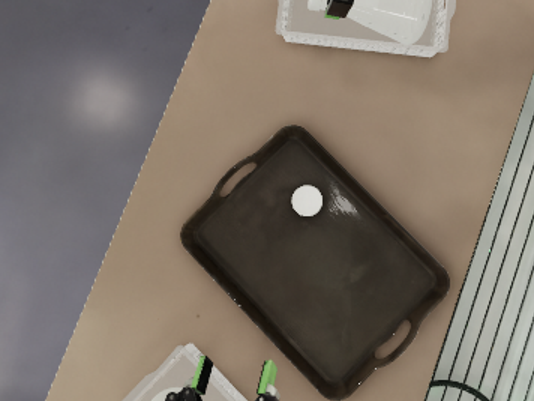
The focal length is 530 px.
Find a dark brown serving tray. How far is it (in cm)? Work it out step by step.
Location: (363, 296)
Edge pixels: (254, 322), (376, 200)
Span in pixels = sqrt((376 - 254)^2 + (322 - 200)^2) = 173 px
Real span: about 29.0 cm
Distance = focal length * real span / span in pixels = 530 * 29.0 / 173 = 88.8 cm
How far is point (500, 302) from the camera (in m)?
1.047
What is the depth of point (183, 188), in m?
0.940
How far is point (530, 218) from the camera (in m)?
1.064
